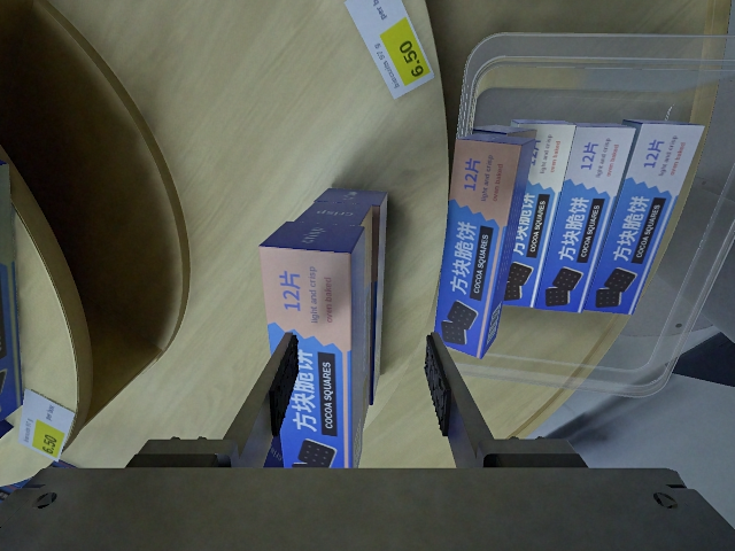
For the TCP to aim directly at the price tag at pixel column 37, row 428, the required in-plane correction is 28.0 cm left and 12.4 cm down.
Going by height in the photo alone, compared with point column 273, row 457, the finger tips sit higher.
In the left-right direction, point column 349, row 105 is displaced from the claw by 1.2 cm left.
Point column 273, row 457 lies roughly 34.7 cm from the fingertips.
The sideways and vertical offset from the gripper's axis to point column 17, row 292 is 23.9 cm left and 0.9 cm up.
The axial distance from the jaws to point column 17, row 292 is 7.0 cm.
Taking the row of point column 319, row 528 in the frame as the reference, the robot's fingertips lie above it.
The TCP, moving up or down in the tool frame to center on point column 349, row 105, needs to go 14.0 cm up.
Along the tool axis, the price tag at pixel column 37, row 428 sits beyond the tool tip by 9.7 cm.
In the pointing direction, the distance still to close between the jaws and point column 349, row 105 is 16.4 cm.
